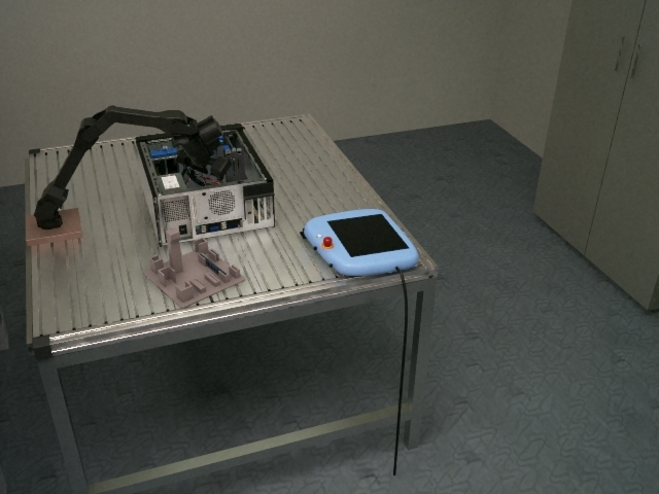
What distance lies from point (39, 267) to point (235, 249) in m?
0.57

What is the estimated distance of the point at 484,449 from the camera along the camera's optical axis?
100.19 inches

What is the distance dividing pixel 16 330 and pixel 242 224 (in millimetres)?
1380

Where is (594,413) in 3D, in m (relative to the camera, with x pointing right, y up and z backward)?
(0.982, -0.616, -2.694)

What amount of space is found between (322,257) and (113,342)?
642mm

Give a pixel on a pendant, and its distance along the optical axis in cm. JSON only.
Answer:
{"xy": [349, 235], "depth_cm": 218.1}

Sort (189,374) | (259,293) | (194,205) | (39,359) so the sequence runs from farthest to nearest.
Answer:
(189,374)
(194,205)
(259,293)
(39,359)

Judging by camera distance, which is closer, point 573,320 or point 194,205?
point 194,205

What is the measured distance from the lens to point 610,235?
3289 millimetres

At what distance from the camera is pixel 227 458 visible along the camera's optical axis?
225.7 cm

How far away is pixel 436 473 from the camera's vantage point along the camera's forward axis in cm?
245.3

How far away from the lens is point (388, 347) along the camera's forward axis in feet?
9.82

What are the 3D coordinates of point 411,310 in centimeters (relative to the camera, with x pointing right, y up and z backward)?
(36.0, -27.9, -320.2)

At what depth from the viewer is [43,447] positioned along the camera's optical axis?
2.53 m

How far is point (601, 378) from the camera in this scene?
2851 millimetres

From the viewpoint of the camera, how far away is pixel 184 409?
2.69 m

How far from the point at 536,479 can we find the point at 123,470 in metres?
1.39

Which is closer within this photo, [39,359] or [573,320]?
[39,359]
